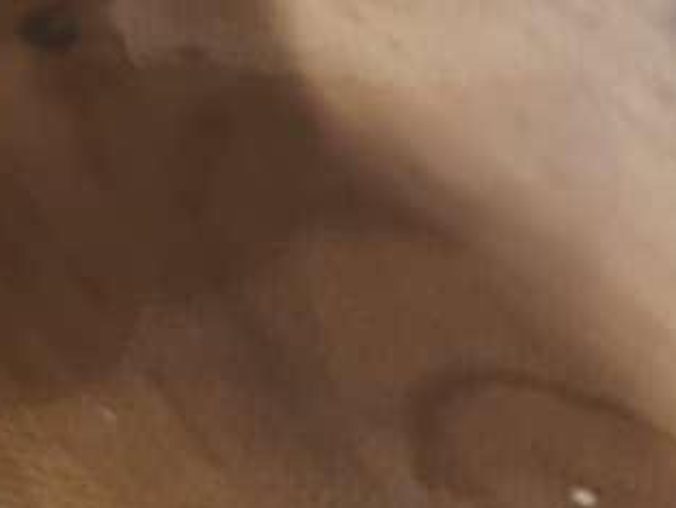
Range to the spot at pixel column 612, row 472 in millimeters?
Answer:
About 166 mm
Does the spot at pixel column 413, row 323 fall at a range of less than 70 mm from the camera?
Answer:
No
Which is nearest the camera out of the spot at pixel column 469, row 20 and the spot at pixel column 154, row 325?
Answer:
The spot at pixel column 469, row 20
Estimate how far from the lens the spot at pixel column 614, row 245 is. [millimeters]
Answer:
About 150 mm
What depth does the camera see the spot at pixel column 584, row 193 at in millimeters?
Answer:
About 147 mm
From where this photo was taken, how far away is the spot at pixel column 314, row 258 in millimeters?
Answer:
About 154 mm
